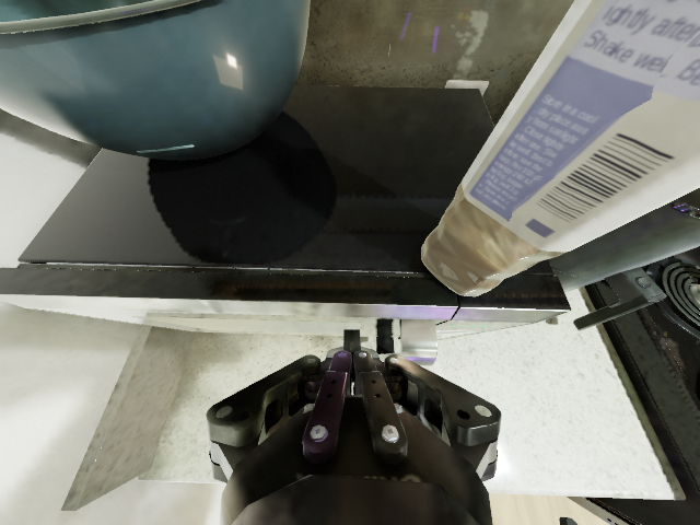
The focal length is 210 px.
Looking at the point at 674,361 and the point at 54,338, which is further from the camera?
the point at 674,361

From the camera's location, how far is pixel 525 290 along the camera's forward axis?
0.558 ft

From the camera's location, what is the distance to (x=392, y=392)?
0.395 feet

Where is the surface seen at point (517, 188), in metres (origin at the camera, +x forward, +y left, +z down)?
(0.084, -0.069, -0.030)

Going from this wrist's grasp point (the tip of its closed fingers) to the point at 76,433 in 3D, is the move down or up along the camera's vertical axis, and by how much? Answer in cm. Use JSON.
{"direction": "down", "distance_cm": 14.4}

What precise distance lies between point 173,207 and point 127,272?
0.073 metres

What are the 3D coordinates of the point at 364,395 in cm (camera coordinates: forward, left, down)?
(9.1, -0.7, 5.9)

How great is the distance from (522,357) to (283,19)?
1.920ft

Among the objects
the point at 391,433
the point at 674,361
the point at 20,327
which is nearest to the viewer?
the point at 391,433

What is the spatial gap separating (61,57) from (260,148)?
15.1cm

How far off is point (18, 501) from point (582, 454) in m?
0.742

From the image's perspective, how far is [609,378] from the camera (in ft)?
1.275

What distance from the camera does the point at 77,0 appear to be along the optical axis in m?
0.215

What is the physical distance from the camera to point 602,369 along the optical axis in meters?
0.396

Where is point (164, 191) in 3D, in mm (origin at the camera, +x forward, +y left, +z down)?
(214, 194, -74)

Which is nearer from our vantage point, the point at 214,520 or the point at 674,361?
the point at 674,361

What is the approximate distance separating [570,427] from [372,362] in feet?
1.624

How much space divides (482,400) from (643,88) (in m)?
0.114

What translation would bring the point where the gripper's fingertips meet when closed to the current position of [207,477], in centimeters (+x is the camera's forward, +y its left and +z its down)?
(15.3, 23.0, 27.7)

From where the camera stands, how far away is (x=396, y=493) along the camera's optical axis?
0.134 feet

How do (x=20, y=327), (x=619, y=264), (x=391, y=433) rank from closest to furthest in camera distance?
1. (x=391, y=433)
2. (x=20, y=327)
3. (x=619, y=264)

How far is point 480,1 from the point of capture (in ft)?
0.865

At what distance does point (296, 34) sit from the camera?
0.527 feet

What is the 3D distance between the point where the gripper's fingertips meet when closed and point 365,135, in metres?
0.237

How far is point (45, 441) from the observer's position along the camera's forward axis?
22.7cm

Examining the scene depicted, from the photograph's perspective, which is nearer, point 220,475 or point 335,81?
point 220,475

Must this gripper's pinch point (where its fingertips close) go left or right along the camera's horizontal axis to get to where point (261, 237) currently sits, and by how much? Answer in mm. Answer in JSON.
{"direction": "left", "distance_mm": 84}
